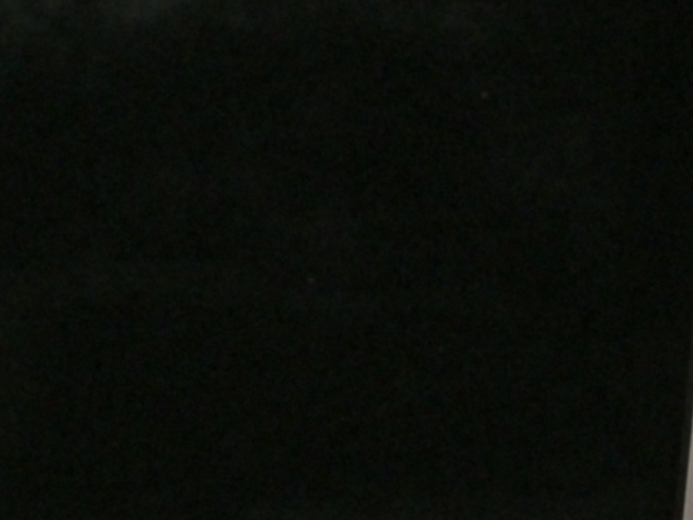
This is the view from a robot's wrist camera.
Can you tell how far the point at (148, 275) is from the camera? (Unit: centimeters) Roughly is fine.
12 centimeters
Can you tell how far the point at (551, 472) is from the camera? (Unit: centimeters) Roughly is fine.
13 centimeters
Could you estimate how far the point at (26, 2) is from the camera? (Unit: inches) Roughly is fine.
5 inches
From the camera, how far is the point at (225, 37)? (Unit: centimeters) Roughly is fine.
12 centimeters
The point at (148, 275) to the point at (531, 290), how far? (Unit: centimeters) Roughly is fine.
3 centimeters
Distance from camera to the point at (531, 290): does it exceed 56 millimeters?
yep
